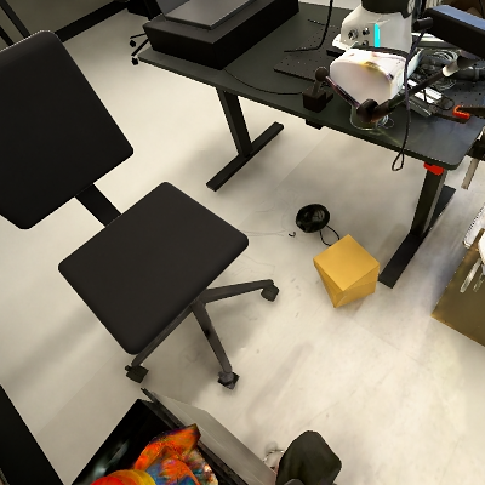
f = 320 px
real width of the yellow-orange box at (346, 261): 0.208 m.
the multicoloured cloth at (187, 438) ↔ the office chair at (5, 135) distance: 0.839 m.
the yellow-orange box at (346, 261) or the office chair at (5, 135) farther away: The yellow-orange box.
